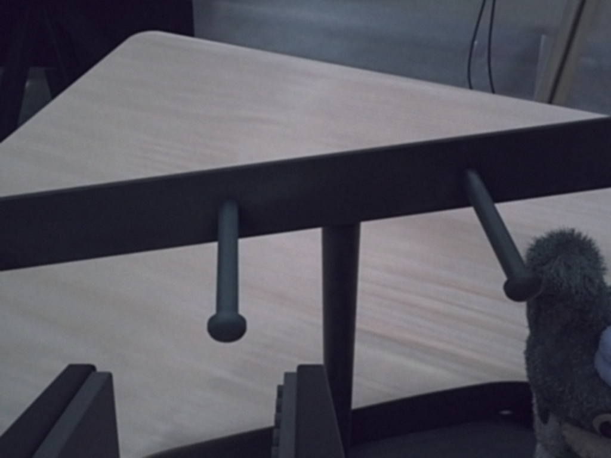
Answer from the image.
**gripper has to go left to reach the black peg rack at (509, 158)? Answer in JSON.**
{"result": false}

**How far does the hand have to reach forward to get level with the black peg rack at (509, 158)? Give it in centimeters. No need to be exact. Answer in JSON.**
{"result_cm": 7}

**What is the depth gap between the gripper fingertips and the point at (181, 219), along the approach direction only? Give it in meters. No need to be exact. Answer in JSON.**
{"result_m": 0.07}

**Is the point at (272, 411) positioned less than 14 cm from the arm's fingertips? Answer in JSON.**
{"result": false}

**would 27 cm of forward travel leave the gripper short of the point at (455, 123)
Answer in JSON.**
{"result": true}

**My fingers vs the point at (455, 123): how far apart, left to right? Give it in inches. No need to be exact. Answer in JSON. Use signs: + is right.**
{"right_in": 6}

